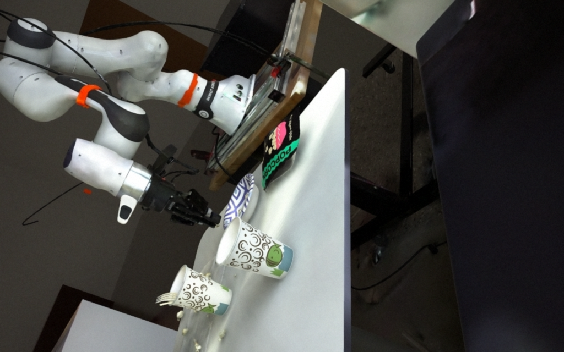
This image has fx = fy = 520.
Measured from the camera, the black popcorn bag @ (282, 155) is 107.8cm away.
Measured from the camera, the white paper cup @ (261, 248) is 87.5cm away.
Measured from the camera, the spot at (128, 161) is 112.2cm away.
